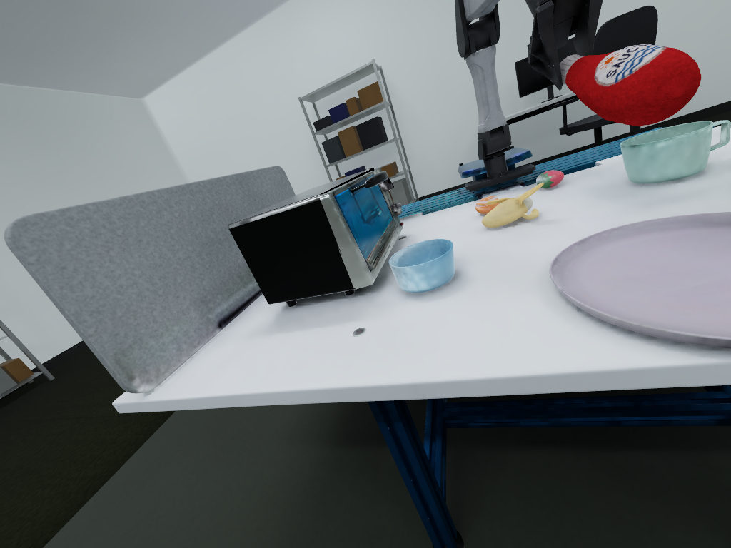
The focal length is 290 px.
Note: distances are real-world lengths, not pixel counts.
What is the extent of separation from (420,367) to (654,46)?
46.6 cm

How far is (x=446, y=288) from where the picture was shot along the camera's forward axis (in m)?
0.47

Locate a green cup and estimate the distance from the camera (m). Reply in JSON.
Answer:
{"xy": [650, 165], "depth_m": 0.546}

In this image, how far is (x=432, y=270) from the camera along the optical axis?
0.46m

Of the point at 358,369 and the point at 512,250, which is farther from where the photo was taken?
the point at 512,250

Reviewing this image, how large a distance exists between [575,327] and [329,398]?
0.29 m

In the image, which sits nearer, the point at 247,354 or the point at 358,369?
the point at 358,369

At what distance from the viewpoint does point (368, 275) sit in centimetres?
52.9

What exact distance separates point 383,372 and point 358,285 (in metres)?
0.22

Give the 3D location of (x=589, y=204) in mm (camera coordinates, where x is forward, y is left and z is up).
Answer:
(580, -451, 140)

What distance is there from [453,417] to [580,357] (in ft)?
1.81

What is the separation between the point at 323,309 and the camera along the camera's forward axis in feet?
1.85

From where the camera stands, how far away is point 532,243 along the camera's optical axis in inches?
20.07

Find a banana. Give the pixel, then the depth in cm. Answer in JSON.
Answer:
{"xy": [517, 203], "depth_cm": 60.4}

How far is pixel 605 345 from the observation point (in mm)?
269

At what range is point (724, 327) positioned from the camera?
0.24 m

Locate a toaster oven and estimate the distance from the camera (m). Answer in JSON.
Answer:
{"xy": [334, 242], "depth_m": 0.509}

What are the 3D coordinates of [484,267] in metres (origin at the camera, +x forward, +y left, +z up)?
(0.492, -0.203, 0.012)

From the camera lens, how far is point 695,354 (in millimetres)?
232

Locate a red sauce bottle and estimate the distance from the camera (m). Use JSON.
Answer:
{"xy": [641, 73], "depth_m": 0.327}

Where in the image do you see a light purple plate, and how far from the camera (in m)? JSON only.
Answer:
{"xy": [643, 275], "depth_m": 0.331}

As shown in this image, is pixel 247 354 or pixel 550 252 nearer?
pixel 550 252

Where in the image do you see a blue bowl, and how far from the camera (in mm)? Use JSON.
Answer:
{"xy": [435, 269], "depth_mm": 457}
